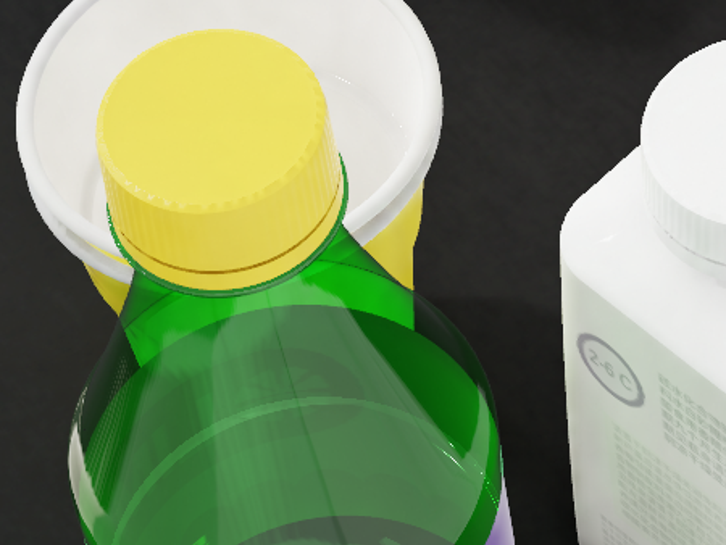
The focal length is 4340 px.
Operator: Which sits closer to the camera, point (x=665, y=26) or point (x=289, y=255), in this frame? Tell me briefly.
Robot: Closer: point (x=289, y=255)
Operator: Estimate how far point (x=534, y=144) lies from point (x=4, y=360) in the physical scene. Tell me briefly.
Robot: Roughly 113 mm in a straight line.
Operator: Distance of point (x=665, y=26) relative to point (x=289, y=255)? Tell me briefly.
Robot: Approximately 319 mm.
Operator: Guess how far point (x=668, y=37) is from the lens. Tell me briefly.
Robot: Approximately 866 mm.
